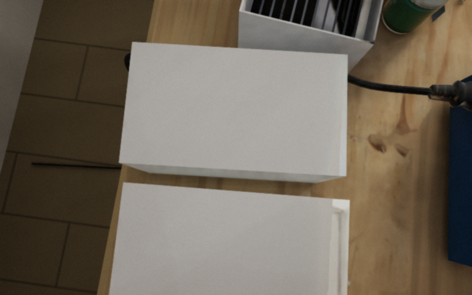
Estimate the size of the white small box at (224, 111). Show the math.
Actual size ≈ 16.5 cm
Edges: (124, 106), (347, 119)
Size in the image = √((347 - 124)² + (119 - 106)²) = 223 px
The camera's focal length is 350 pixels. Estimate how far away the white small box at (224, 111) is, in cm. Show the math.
Distance from the camera = focal length · actual size / size in the image = 350 · 16.5 / 223 = 25.9 cm
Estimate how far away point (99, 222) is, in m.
1.150
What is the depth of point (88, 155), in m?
1.183
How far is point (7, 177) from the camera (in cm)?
117.0
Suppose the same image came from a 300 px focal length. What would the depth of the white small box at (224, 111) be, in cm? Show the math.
Distance from the camera = focal length · actual size / size in the image = 300 · 16.5 / 223 = 22.2 cm
